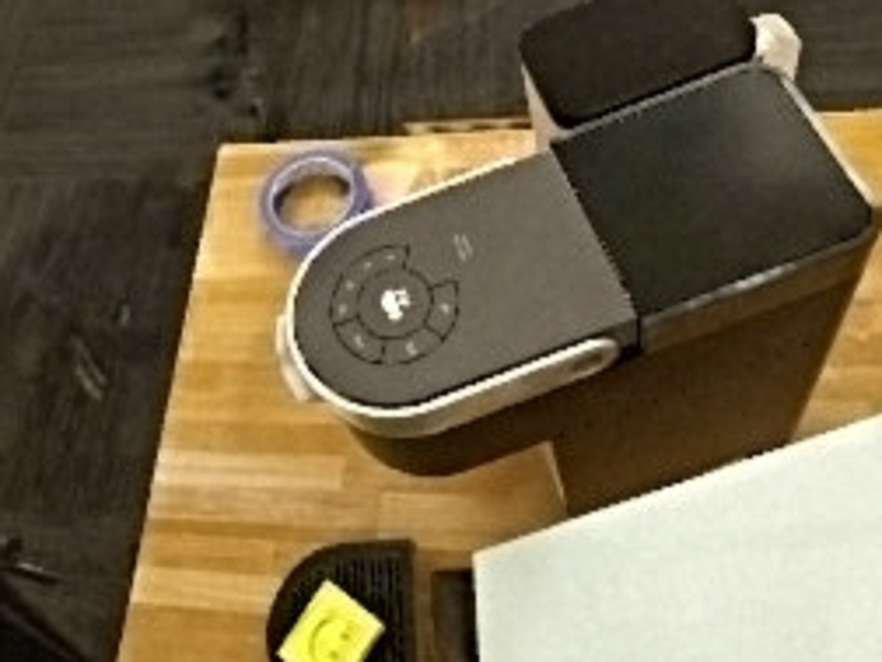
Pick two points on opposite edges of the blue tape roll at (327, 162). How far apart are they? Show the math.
Actual size ≈ 10.3 cm
Edge pixels: (266, 230), (356, 162)
Apparent size = √((356 - 266)² + (230 - 162)²) = 113 px
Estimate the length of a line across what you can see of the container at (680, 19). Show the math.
Actual size ≈ 12.1 cm
Edge pixels: (532, 82), (738, 3)
Apparent size = √((738 - 532)² + (82 - 3)²) = 221 px
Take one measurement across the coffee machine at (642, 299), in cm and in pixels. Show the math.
Actual size ≈ 27.9 cm
Edge pixels: (342, 419), (881, 204)
Apparent size = √((881 - 342)² + (419 - 204)²) = 580 px
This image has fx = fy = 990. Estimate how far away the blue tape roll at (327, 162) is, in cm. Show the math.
Depth = focal length × actual size / apparent size = 990 × 10.3 / 113 = 90.2 cm
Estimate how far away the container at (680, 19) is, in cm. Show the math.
Depth = focal length × actual size / apparent size = 990 × 12.1 / 221 = 54.2 cm
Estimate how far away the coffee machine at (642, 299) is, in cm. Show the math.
Depth = focal length × actual size / apparent size = 990 × 27.9 / 580 = 47.6 cm
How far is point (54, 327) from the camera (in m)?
1.834
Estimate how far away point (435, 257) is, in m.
0.518
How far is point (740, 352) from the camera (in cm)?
53.6
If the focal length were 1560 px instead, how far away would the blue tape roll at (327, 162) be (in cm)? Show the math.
Depth = focal length × actual size / apparent size = 1560 × 10.3 / 113 = 142.2 cm
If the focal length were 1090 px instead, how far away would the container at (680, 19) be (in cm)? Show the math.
Depth = focal length × actual size / apparent size = 1090 × 12.1 / 221 = 59.7 cm
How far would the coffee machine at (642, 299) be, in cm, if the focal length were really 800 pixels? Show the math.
Depth = focal length × actual size / apparent size = 800 × 27.9 / 580 = 38.5 cm
